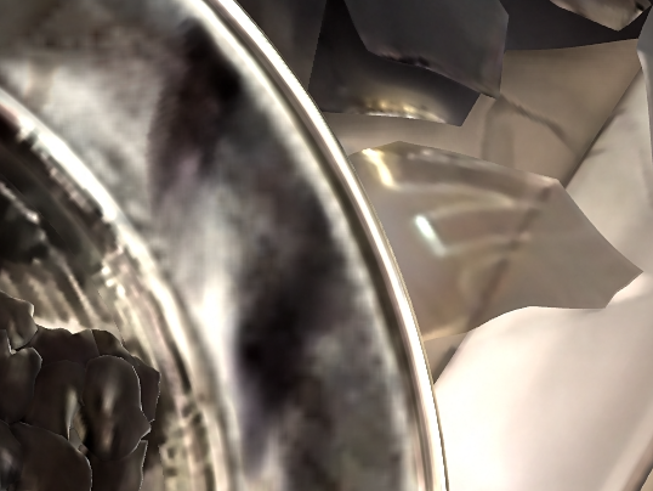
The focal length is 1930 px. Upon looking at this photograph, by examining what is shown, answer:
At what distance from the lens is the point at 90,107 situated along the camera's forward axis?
330mm

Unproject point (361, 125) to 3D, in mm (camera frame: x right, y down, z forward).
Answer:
(7, -23, 380)

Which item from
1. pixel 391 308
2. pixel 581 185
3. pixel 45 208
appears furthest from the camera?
pixel 581 185

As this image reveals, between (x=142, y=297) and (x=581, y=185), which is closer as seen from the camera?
(x=142, y=297)

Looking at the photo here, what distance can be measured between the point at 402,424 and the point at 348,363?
15 millimetres

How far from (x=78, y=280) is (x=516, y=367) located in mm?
88

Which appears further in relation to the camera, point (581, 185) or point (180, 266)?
point (581, 185)

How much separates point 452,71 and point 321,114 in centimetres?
5.7

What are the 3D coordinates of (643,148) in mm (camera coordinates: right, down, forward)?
(66, -20, 403)

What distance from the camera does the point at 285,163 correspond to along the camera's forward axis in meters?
0.317

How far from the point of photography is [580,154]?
40.8cm

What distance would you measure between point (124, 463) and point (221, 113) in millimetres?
61

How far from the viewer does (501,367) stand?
0.371m

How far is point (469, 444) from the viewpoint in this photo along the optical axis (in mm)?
359

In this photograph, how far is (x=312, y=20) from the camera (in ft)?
1.177

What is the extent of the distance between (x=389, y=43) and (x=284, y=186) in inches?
2.06

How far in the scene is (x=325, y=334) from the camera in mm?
321

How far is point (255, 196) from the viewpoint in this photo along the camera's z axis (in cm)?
32.3

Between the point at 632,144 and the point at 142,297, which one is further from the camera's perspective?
the point at 632,144

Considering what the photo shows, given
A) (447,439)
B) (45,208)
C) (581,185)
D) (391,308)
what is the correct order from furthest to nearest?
(581,185)
(447,439)
(45,208)
(391,308)

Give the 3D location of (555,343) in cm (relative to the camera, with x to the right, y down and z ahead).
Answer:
(4.4, 1.9, 37.1)

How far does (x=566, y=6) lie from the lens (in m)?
0.372

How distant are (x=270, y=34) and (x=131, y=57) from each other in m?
0.044
